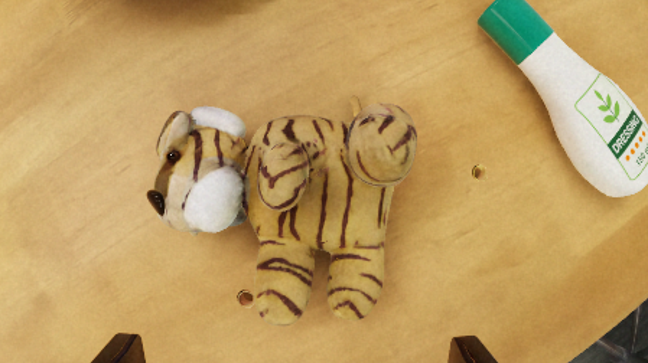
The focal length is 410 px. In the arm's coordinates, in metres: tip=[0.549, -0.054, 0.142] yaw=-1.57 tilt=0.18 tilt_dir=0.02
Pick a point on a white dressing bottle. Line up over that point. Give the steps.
White dressing bottle: at (595, 113)
Going straight down, the gripper lands at: (300, 297)
Gap right in the image ≈ 0.170 m
Gap up in the image ≈ 0.100 m
Image right, in the arm's axes = (cos(yaw), sin(yaw)) = (cos(-1.57), sin(-1.57)) = (0.001, -1.000)
Image up, in the arm's axes = (-sin(yaw), cos(yaw)) = (1.000, 0.001)
Move = gap right × image right + gap up × image up = 0.170 × (0.001, -1.000) + 0.100 × (1.000, 0.001) = (0.100, -0.170) m
New position = tip + move = (0.549, -0.054) + (0.100, -0.170) = (0.649, -0.224) m
Length of the move = √(0.100² + (-0.170)²) = 0.197 m
Lined up already (within 0.02 m)? 0.197 ≥ 0.02, so no
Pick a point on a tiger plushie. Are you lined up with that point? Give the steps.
Tiger plushie: at (293, 195)
Going straight down, the gripper lands at: (300, 297)
Gap right in the image ≈ -0.002 m
Gap up in the image ≈ 0.046 m
Image right, in the arm's axes = (cos(yaw), sin(yaw)) = (cos(-1.57), sin(-1.57)) = (0.001, -1.000)
Image up, in the arm's axes = (-sin(yaw), cos(yaw)) = (1.000, 0.001)
Move = gap right × image right + gap up × image up = -0.002 × (0.001, -1.000) + 0.046 × (1.000, 0.001) = (0.046, 0.002) m
New position = tip + move = (0.549, -0.054) + (0.046, 0.002) = (0.595, -0.052) m
Length of the move = √(0.046² + 0.002²) = 0.046 m
Lined up (within 0.02 m)? 0.046 ≥ 0.02, so no
